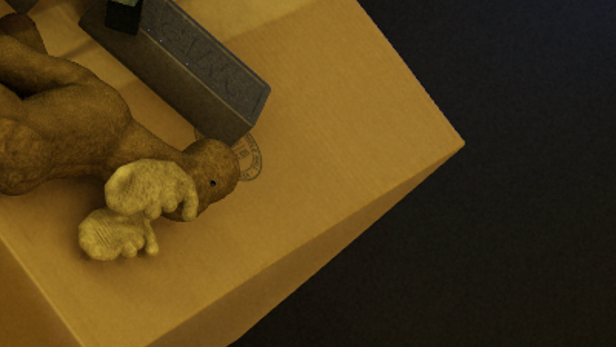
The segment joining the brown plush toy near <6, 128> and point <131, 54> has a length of 0.19m.
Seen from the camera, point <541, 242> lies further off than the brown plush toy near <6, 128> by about 0.87m.
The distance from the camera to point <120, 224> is 2.09m.
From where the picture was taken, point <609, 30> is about 3.16m away.
